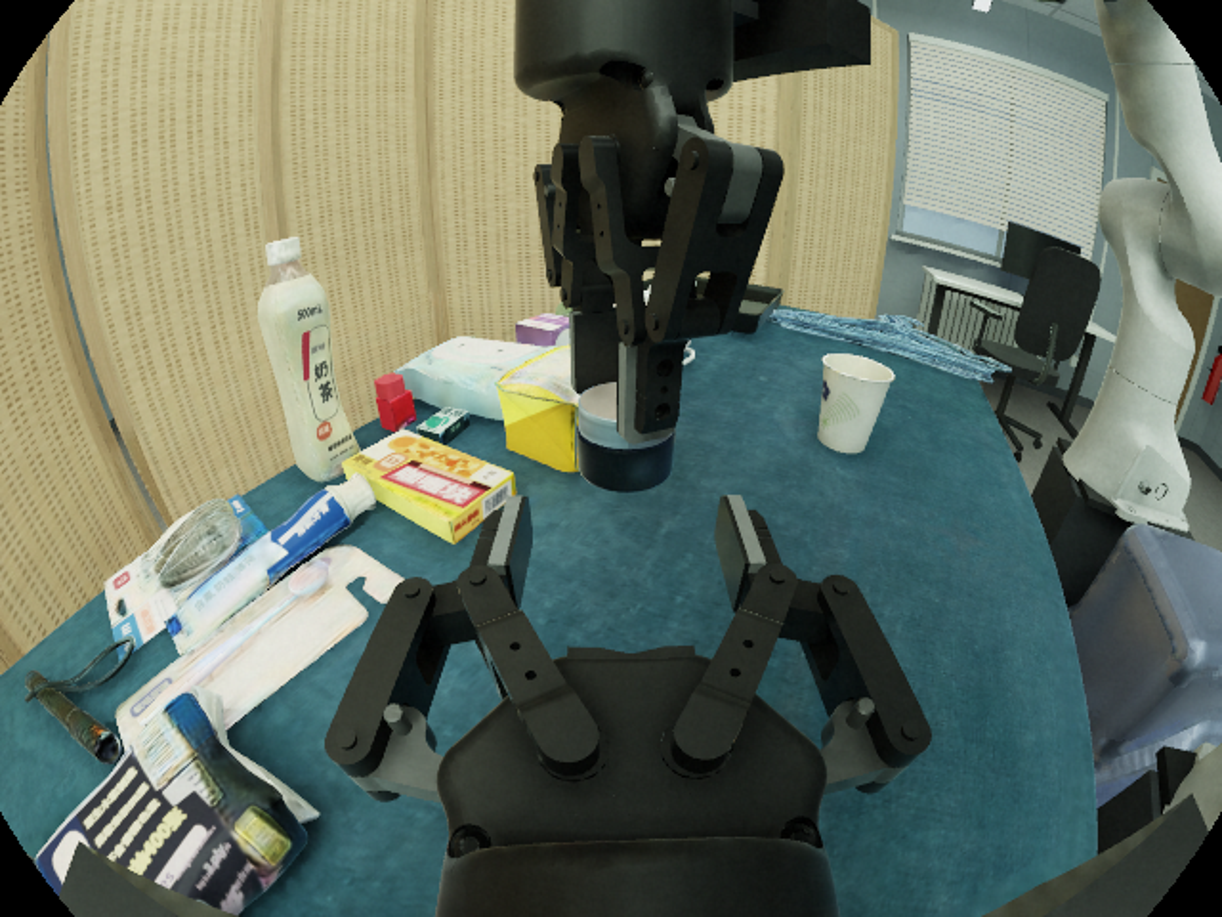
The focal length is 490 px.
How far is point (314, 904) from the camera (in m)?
0.120
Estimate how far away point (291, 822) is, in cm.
13.2
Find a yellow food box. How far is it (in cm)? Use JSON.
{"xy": [396, 461], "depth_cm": 39.5}
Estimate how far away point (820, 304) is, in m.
1.380
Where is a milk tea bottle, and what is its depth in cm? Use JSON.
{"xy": [306, 325], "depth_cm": 33.9}
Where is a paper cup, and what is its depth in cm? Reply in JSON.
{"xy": [844, 404], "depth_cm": 42.6}
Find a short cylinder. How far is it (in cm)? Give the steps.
Location: (650, 465)
Edges: (578, 459), (673, 460)
Size in pixels = √((673 - 578)² + (460 - 459)²) = 95 px
Real size ≈ 3.9 cm
Depth = focal length × real size / size in pixels = 490 × 3.9 / 95 = 20.1 cm
